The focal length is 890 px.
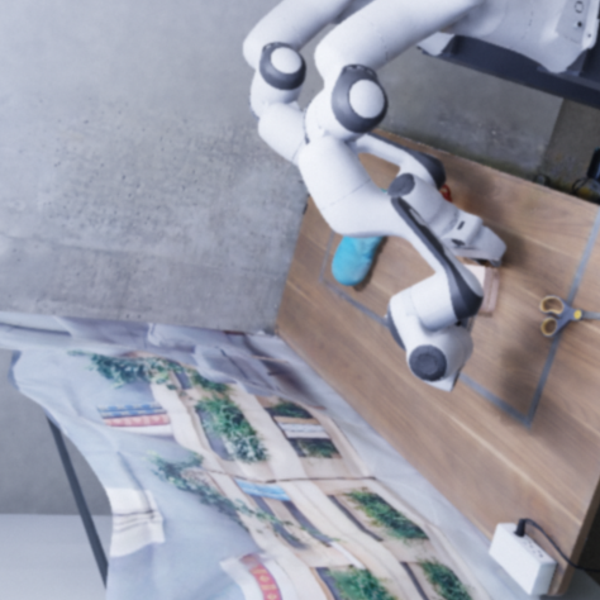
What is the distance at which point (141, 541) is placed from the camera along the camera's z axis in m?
1.489

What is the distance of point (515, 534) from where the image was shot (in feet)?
5.765

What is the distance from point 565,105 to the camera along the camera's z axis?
3099mm

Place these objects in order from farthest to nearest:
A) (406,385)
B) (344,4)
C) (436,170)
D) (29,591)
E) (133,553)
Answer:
1. (29,591)
2. (406,385)
3. (344,4)
4. (436,170)
5. (133,553)

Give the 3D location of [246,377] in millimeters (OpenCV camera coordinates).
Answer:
(-149, 216, 2491)

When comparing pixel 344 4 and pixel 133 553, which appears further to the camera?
pixel 344 4

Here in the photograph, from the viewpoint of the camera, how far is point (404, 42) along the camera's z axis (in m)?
1.626

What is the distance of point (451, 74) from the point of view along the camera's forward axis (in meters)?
2.897

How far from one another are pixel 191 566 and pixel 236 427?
611 mm

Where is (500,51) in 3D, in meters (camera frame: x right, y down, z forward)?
(0.526, -0.652, 2.293)

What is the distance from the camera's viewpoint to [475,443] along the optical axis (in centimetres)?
195.6

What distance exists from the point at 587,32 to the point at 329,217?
0.694m

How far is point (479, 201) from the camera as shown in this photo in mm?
2051

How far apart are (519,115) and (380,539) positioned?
181.5 cm

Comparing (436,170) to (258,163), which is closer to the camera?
(436,170)

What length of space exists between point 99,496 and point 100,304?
668 mm

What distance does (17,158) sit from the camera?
2487 mm
